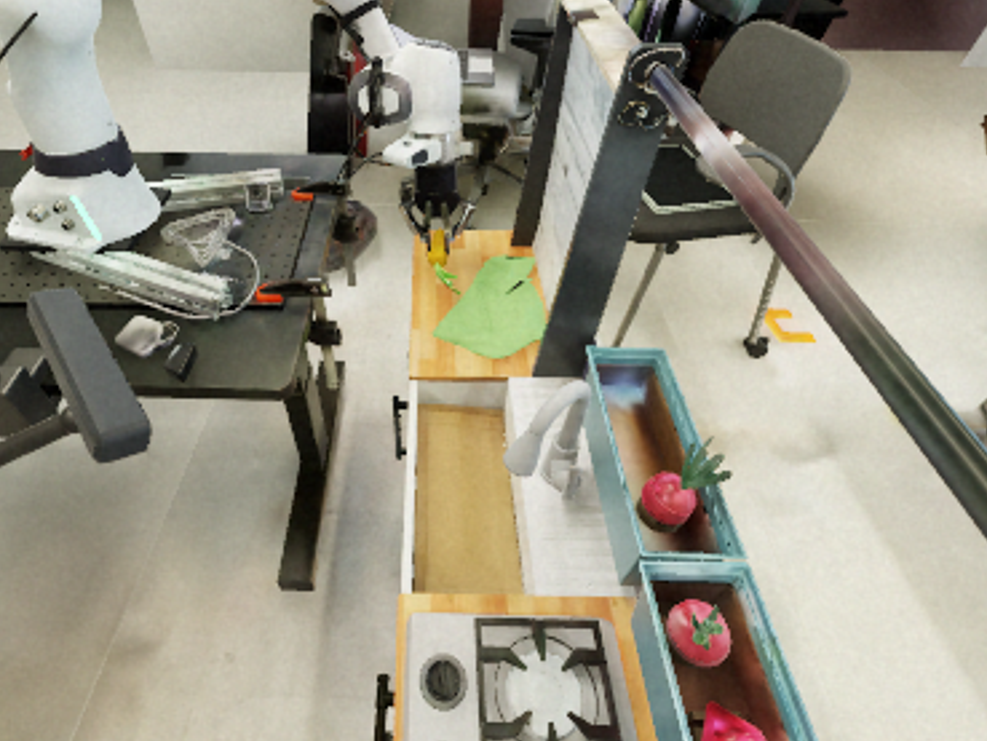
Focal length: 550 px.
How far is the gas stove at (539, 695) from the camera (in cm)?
57.2
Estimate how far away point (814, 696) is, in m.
1.045
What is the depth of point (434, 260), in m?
0.999
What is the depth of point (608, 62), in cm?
62.3
